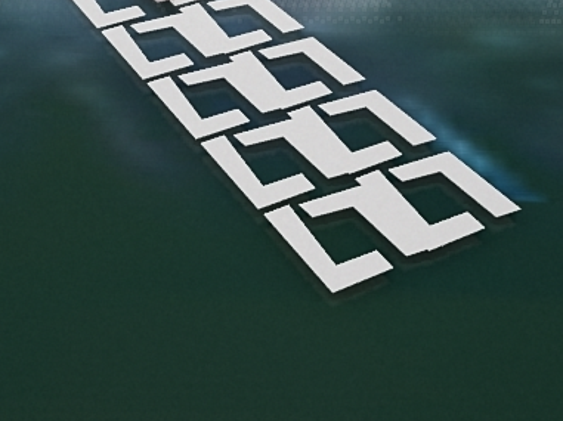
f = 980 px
Question: I'd like to know which is nearer the camera: the point at (386, 216) or the point at (117, 11). Answer in JSON.
Answer: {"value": "point at (386, 216)"}

Question: I'd like to know which is nearer the camera: the point at (321, 250) or the point at (265, 73). Answer in JSON.
Answer: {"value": "point at (321, 250)"}

Question: What's the distance to the point at (420, 138) from the camera position, in centimetres? Answer in JSON.
Answer: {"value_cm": 21.8}

Question: Looking at this photo, what's the depth of the point at (373, 172), in centimetres? Answer in JSON.
Answer: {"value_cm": 20.9}

